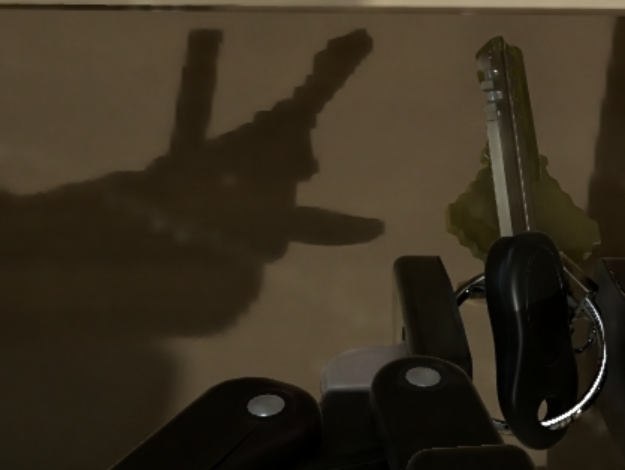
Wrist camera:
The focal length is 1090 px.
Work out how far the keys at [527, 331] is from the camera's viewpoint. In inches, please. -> 6.1 inches, roughly.
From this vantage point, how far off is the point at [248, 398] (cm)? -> Looks like 12.2 centimetres.
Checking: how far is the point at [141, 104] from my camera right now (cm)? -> It's roughly 24.4 centimetres from the lens.
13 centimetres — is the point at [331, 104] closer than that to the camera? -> no
